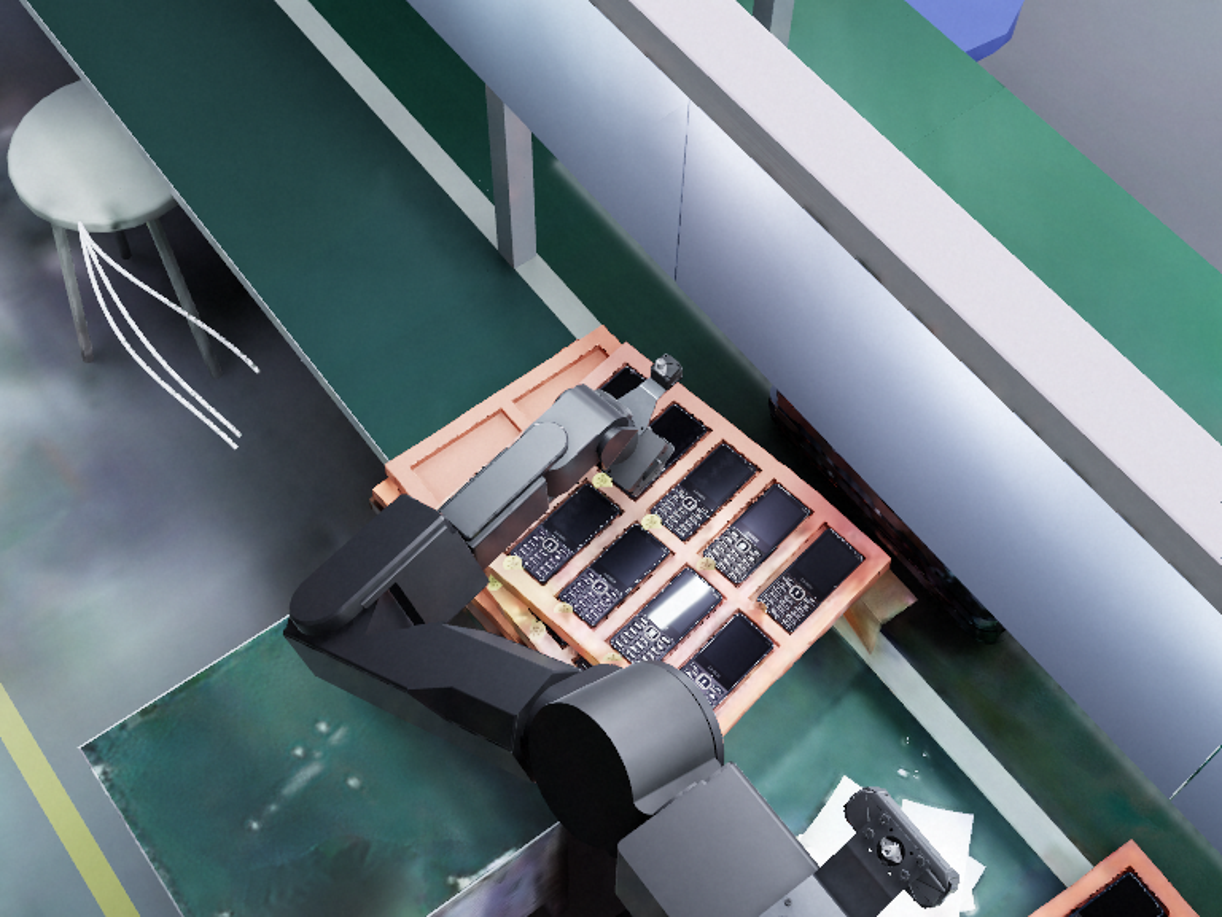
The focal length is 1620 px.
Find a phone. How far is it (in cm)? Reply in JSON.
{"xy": [818, 569], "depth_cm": 179.4}
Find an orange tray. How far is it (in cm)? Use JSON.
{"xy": [632, 513], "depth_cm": 181.9}
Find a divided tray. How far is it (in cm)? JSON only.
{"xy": [1071, 895], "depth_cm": 171.1}
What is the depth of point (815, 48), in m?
2.360
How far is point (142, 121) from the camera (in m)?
2.272
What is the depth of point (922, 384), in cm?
119.1
